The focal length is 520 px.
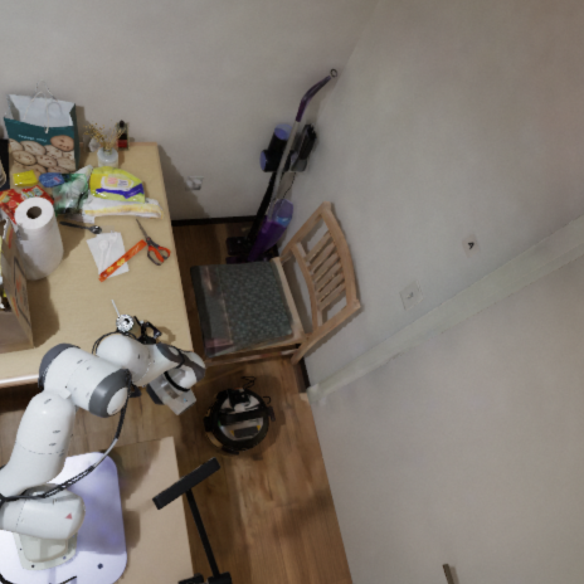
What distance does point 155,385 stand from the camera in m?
1.50

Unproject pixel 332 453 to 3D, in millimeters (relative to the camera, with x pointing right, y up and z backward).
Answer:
(194, -769, -2486)

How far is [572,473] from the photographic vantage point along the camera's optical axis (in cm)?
120.8

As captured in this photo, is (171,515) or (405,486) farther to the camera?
(405,486)

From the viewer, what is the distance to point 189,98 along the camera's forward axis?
195.7 centimetres

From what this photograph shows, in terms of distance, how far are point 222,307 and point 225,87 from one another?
884mm

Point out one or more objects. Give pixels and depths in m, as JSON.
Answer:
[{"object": "wooden chair", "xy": [295, 337], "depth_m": 2.320}, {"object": "paper towel roll", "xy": [47, 251], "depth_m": 1.650}]

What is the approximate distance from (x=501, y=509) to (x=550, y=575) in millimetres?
187

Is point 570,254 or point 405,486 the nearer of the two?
point 570,254

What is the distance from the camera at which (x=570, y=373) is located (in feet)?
3.88

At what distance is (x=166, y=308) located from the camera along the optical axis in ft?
6.15

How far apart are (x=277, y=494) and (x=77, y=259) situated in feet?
4.70

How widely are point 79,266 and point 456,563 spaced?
159.5 centimetres

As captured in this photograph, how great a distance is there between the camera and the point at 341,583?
95.45 inches

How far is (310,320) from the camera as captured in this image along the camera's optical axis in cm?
258.1

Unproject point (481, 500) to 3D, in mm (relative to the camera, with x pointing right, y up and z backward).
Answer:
(546, -601, -1515)

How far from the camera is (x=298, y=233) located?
2357 mm

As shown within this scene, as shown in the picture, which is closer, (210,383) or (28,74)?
(28,74)
